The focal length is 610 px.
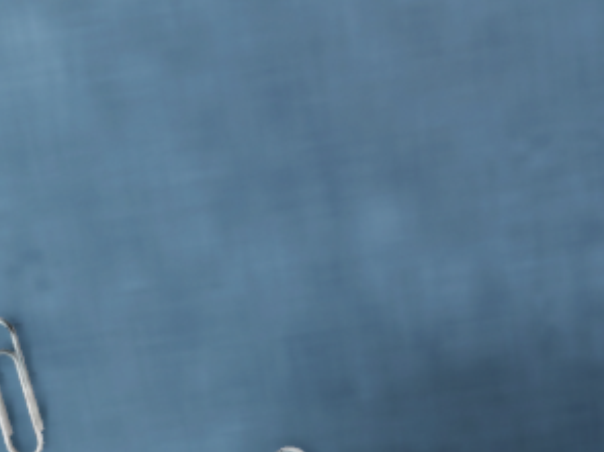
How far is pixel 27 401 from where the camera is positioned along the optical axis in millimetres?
110

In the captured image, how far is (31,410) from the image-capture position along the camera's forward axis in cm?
11.0

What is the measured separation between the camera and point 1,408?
110 millimetres

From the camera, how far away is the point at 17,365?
0.358ft
